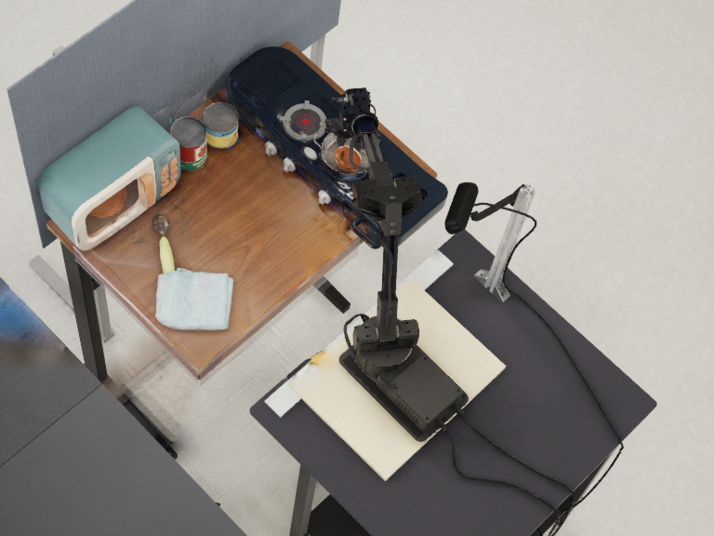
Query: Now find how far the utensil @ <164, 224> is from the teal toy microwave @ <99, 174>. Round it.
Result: 0.2 m
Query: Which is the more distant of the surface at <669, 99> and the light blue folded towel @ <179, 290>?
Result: The surface at <669, 99>
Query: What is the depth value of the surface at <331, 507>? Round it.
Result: 2.9 m
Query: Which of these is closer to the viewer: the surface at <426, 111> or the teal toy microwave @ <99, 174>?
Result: The teal toy microwave @ <99, 174>
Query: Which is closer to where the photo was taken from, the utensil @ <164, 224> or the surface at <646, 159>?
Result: The utensil @ <164, 224>
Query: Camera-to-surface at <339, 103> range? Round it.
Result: 2.7 m
